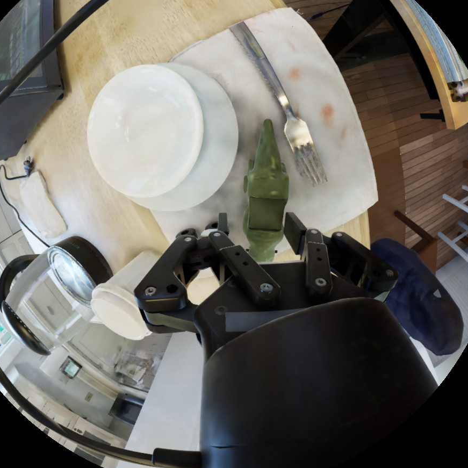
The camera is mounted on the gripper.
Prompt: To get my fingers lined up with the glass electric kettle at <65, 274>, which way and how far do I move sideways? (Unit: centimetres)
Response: The side offset from the fingertips to the glass electric kettle at <65, 274> works out to 27.0 cm to the left.

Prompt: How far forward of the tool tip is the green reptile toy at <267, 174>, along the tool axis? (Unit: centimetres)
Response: Along the gripper's pointing direction, the green reptile toy at <267, 174> lies ahead of the fingertips by 0.7 cm.

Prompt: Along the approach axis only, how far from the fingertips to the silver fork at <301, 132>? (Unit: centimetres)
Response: Measured along the approach axis, the fingertips are short of the silver fork at <301, 132> by 4.5 cm.

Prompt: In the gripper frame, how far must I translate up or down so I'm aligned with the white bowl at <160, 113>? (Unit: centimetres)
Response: In the end effector's frame, the vertical correction needed to align with the white bowl at <160, 113> is 10.1 cm up.

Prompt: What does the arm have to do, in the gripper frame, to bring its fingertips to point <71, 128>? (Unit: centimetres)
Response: The hand-frame displacement from the fingertips to point <71, 128> is 26.8 cm to the left, 10.6 cm up and 10.2 cm forward.

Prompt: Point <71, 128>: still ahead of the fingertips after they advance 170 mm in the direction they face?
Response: no

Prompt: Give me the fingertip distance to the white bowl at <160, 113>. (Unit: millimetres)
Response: The white bowl at <160, 113> lies roughly 157 mm from the fingertips.

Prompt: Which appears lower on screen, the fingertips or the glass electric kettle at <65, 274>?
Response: The glass electric kettle at <65, 274> is lower in the picture.

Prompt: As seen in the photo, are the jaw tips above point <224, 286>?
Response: Yes.

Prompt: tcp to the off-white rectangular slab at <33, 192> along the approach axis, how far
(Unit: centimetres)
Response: The gripper's remaining advance to be level with the off-white rectangular slab at <33, 192> is 11.3 cm.

